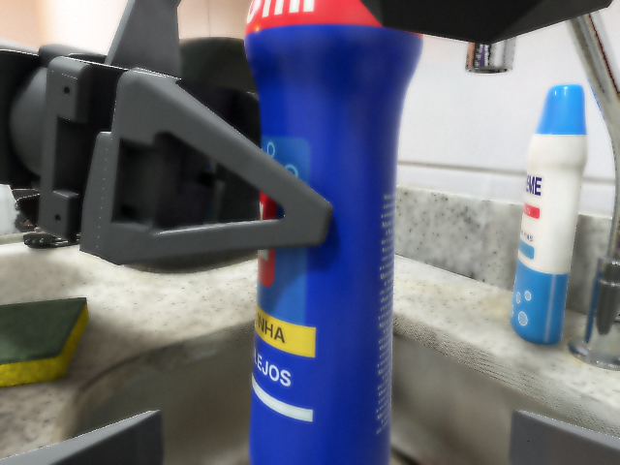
Could you check if the white bottle seen at <542, 202> is closer to the camera than 30 in? Yes or no?
Answer:
Yes.
Estimate the distance that separates the surface at <542, 54> and the white bottle seen at <542, 202>. I need it in inches.
Answer:
7.2 in.
For this image, is the surface at <112, 405> less than 30 in away from the camera? Yes or no?
Answer:
Yes.
How far is the surface at <458, 125> to the surface at <114, 190>? I need it in inches.
Answer:
18.2 in.
From the camera's viewpoint, is the surface at <365, 379> closer in than the surface at <581, 8>? Yes or no?
Answer:
No.
